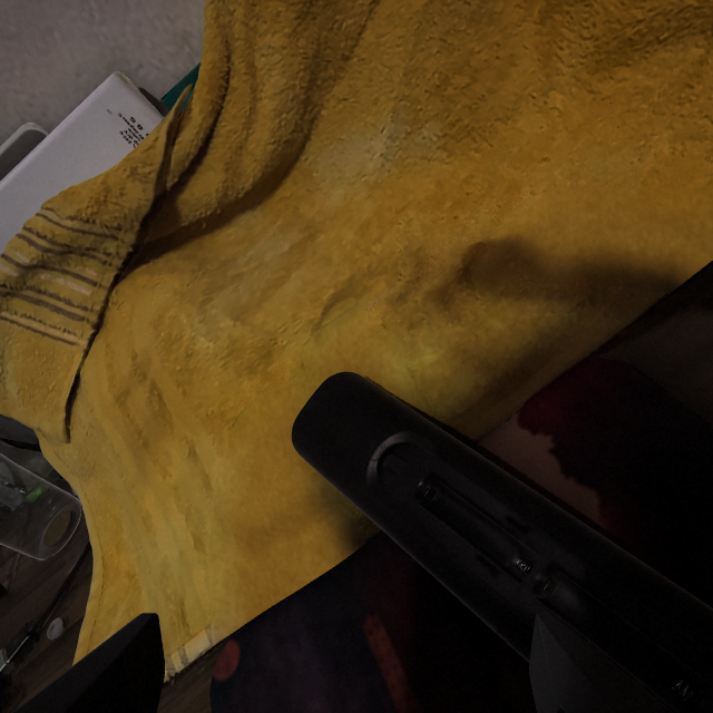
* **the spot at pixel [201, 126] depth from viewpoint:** 14 inches
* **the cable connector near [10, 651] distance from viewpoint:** 15 inches
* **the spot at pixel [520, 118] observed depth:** 13 inches
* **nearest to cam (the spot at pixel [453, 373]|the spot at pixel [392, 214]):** the spot at pixel [453, 373]
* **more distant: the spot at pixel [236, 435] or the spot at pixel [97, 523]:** the spot at pixel [97, 523]
